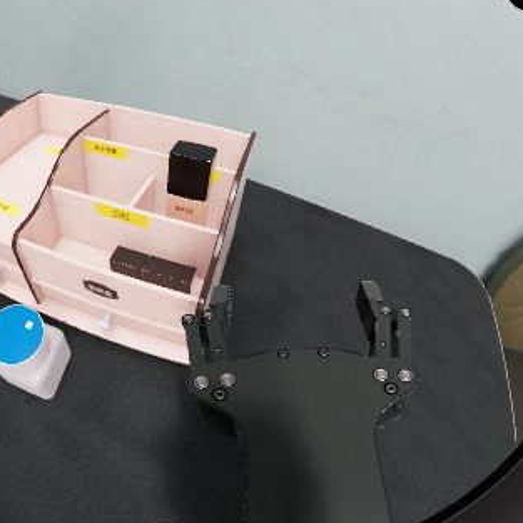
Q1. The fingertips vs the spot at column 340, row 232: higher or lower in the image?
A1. lower

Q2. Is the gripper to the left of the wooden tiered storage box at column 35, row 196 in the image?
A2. nope

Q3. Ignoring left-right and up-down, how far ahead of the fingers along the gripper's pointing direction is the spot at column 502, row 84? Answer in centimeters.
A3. about 23.5cm

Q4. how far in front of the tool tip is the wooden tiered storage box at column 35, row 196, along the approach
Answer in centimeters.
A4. about 9.4cm

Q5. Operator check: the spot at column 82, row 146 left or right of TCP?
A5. left

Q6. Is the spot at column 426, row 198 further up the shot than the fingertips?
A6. yep

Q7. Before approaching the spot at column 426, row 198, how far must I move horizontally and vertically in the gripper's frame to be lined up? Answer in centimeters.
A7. right 22.7cm, down 6.1cm

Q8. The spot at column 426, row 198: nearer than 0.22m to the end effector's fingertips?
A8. nope

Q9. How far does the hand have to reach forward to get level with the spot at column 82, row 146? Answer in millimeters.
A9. about 138mm

